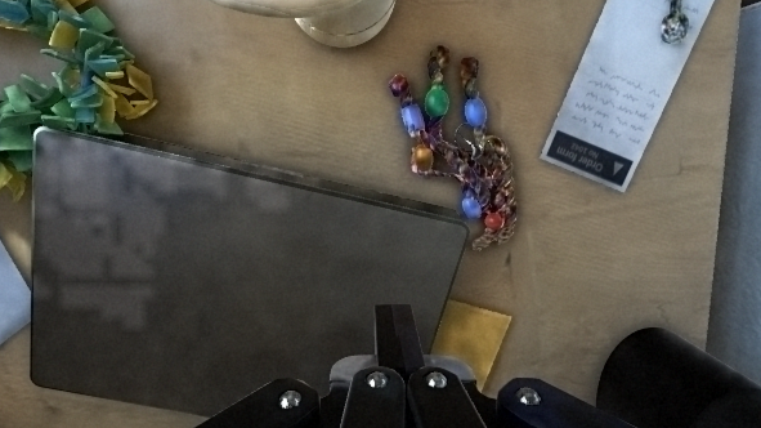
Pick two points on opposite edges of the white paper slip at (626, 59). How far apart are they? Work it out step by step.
Actual span ≈ 9.1 cm
Opposite edges: (588, 43), (675, 81)
Apparent span = √((675 − 588)² + (81 − 43)²) = 95 px
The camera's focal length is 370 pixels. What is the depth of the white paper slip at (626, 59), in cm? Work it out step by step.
Depth = focal length × actual span / apparent span = 370 × 9.1 / 95 = 35.4 cm
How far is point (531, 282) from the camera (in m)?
0.371
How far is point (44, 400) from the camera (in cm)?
36.9
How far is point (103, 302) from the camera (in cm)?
32.5
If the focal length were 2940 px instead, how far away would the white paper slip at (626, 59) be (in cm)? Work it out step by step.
Depth = focal length × actual span / apparent span = 2940 × 9.1 / 95 = 281.6 cm
